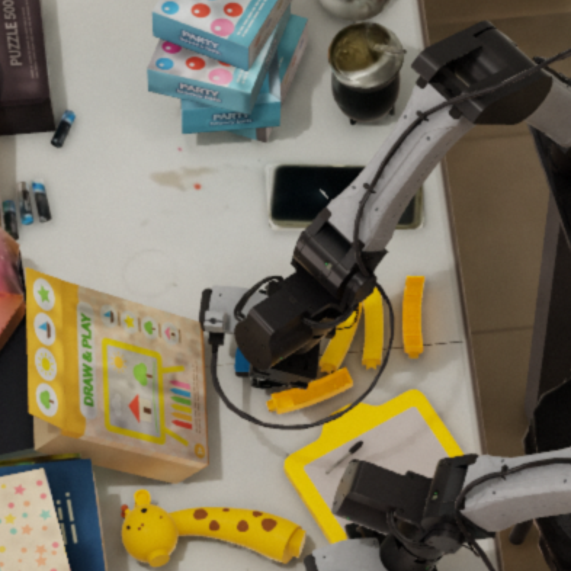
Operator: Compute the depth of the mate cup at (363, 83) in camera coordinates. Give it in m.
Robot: 3.3
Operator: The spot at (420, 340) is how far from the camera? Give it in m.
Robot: 3.2
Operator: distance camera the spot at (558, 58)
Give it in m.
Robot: 2.9
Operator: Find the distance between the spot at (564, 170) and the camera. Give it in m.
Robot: 3.3
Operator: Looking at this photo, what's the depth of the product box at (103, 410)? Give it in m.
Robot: 3.1
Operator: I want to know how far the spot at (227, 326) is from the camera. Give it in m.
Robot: 3.1
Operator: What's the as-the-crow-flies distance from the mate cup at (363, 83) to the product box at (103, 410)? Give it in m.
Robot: 0.5
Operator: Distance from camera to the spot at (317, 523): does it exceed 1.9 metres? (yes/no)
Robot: Yes.
